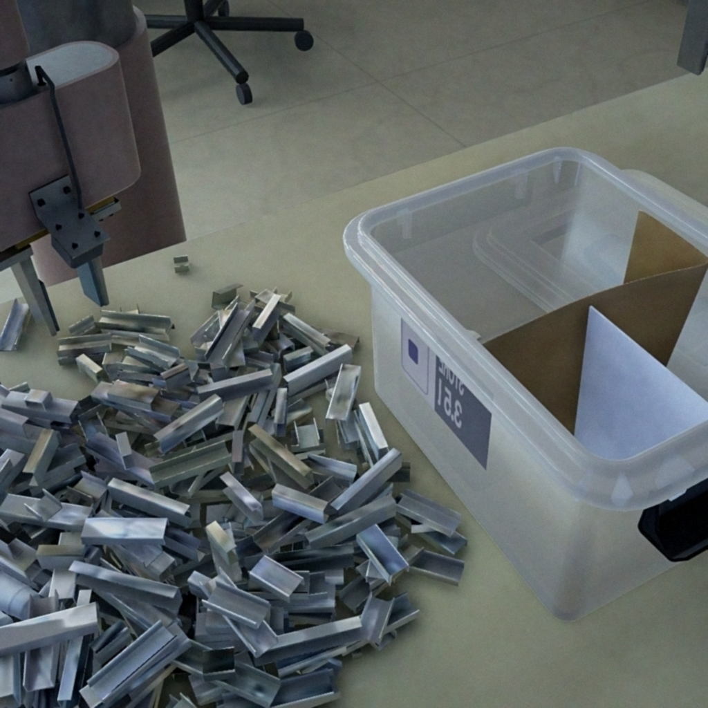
Which is farther from the spot the photo was taken from, the metal strip @ (123,529) or the long metal channel @ (115,320)? Reply in plain English. In this photo, of the metal strip @ (123,529) and the long metal channel @ (115,320), the more distant one is the long metal channel.
Estimate, in the real 3D scene, the distance from the long metal channel @ (115,320) to the metal strip @ (123,529). Reply in plain English. Between the long metal channel @ (115,320) and the metal strip @ (123,529), the distance is 20.4 cm.
Less than 30 cm between the lens and the point at (463,693)? Reply YES or NO. NO
The point at (54,671) — depth? Reply in plain English. The depth of the point at (54,671) is 40.2 cm.
Which is closest to the camera between the point at (321,547) and the point at (247,104)? Reply in plain English. Measured from the camera, the closer of the point at (321,547) and the point at (247,104) is the point at (321,547).
Depth estimate for the point at (424,558), please. Reply in plain English. From the viewpoint of this photo, the point at (424,558) is 47.9 cm away.
From the point at (463,693), how far is the point at (88,199)? Reply in plain English. The Euclidean distance from the point at (463,693) to the point at (88,199) measures 36.6 cm.
